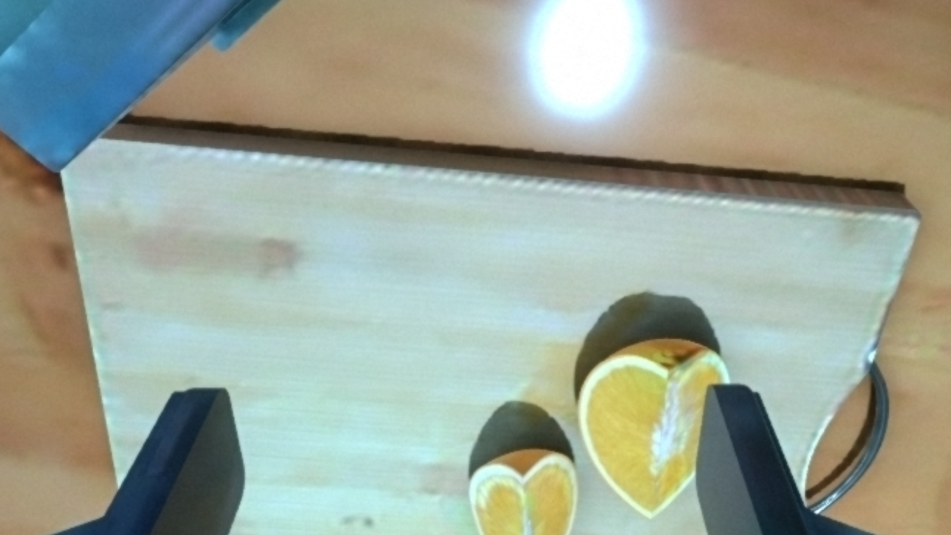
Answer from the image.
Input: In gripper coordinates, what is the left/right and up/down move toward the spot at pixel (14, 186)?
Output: Shift 19.4 cm left and 5.4 cm down.
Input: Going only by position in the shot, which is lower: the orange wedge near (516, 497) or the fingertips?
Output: In the shot, the orange wedge near (516, 497) appears lower than the fingertips.
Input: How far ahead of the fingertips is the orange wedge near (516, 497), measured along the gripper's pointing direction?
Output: Something like 14.2 cm.
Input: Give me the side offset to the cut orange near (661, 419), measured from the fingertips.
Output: 6.4 cm right, approximately.
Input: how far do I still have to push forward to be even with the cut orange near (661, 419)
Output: Around 13.7 cm forward.
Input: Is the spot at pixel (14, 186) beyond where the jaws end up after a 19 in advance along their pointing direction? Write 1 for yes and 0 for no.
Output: 0
